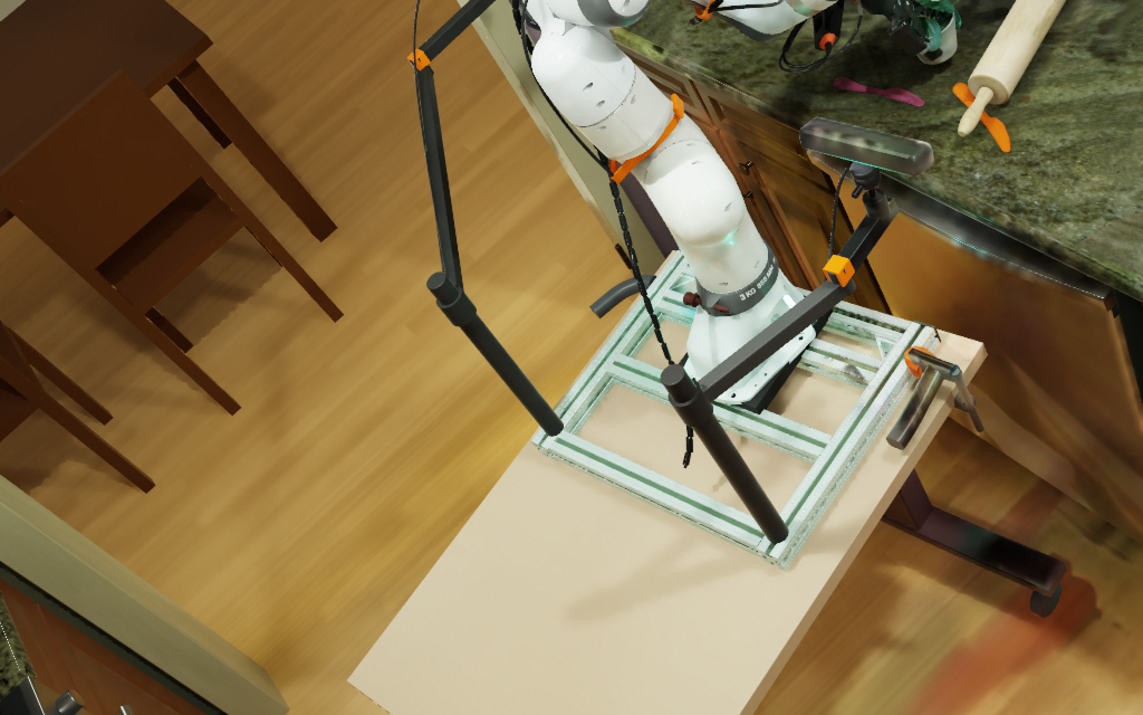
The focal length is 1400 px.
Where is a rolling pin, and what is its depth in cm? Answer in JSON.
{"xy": [996, 87], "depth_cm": 201.7}
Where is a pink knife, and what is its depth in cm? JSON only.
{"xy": [851, 85], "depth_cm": 220.6}
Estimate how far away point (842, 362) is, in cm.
205.4
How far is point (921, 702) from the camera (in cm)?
253.6
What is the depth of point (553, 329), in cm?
354.3
